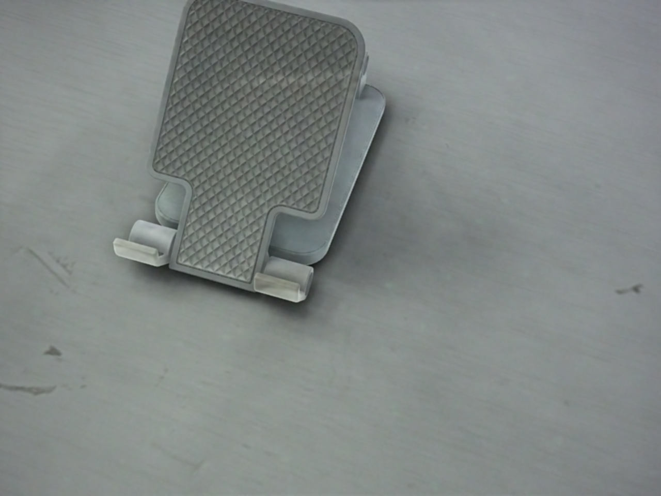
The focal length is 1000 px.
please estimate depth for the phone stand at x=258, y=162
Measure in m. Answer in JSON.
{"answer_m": 0.339}
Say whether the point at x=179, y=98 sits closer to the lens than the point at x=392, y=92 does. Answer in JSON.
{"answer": true}
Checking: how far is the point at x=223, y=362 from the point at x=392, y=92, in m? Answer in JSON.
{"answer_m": 0.170}
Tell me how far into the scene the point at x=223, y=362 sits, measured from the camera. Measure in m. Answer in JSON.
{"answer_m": 0.327}
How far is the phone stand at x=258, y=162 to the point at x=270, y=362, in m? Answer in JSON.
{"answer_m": 0.068}
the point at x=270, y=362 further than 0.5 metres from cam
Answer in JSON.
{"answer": false}
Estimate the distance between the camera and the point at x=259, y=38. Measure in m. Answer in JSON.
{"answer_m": 0.336}
